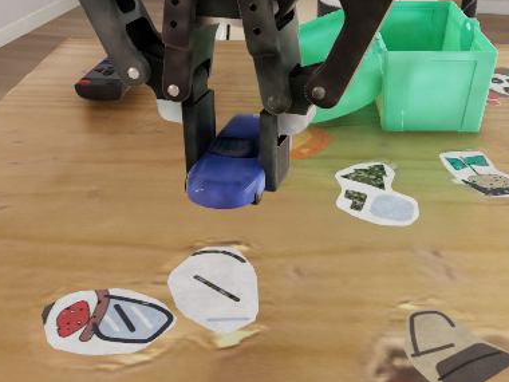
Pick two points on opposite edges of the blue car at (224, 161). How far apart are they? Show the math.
True span ≈ 2.7 cm
Opposite edges: (196, 161), (259, 161)
Span in pixels = 259 - 196 = 63 px
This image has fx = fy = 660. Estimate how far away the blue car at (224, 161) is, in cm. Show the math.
Distance from the camera = focal length * true span / span in pixels = 660 * 2.7 / 63 = 28.3 cm
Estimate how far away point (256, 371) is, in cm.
26.4
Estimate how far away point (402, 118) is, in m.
0.463
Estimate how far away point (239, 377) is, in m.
0.262
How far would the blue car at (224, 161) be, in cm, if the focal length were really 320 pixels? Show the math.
Distance from the camera = focal length * true span / span in pixels = 320 * 2.7 / 63 = 13.7 cm
